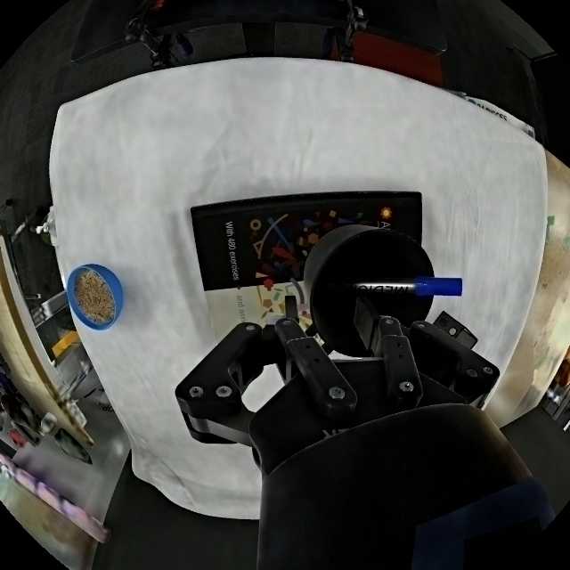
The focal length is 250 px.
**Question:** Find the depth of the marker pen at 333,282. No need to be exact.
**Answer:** That's 26 cm.

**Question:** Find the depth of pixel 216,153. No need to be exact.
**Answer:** That's 26 cm.

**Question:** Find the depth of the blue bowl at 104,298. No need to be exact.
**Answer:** That's 28 cm.

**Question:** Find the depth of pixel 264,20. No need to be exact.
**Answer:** That's 19 cm.

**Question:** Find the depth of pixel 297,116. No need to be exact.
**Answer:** That's 24 cm.

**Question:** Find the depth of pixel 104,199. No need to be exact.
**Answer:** That's 26 cm.

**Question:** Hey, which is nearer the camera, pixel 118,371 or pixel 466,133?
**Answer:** Should be pixel 466,133.

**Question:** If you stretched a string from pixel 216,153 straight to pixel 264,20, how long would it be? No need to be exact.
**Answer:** The distance is about 21 cm.

